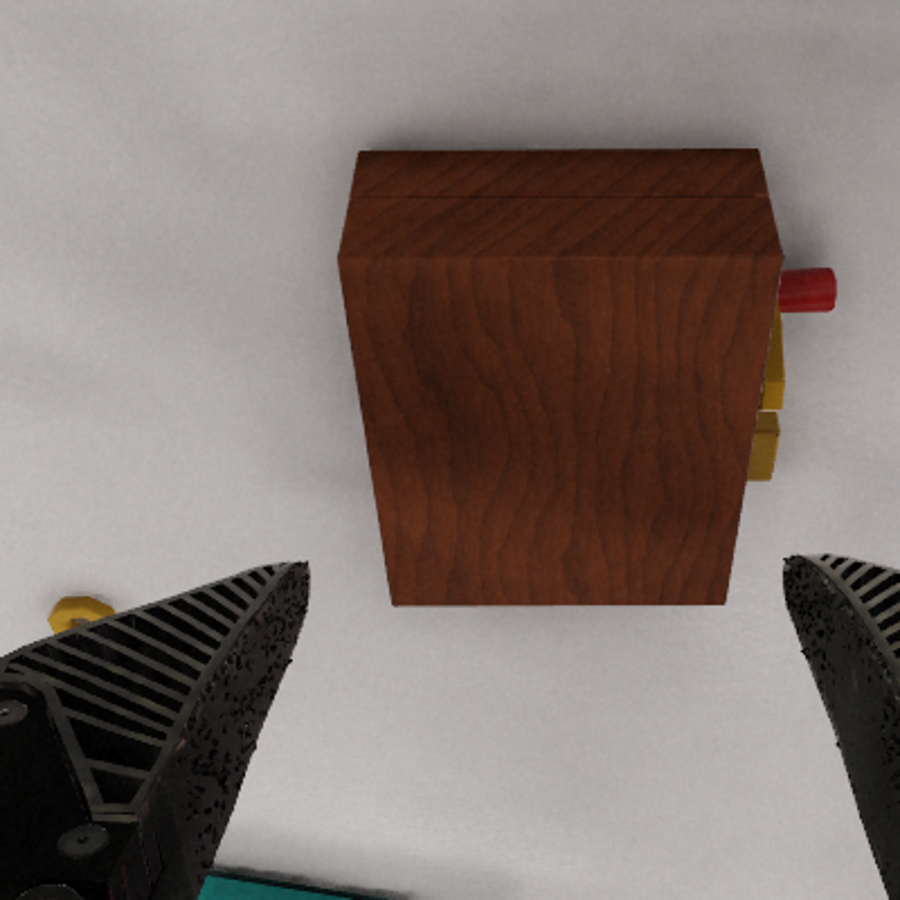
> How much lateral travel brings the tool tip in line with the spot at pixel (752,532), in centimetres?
4.3 centimetres right
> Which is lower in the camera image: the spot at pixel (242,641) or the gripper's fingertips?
the spot at pixel (242,641)
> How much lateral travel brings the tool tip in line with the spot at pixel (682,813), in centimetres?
3.9 centimetres right
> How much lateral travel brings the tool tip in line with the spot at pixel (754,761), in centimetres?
5.5 centimetres right
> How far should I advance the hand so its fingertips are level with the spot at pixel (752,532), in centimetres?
3.5 centimetres
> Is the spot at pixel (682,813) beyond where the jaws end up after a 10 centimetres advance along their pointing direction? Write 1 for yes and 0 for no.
0
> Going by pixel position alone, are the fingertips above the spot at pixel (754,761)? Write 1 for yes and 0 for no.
1
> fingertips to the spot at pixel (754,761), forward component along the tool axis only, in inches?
2.5 inches
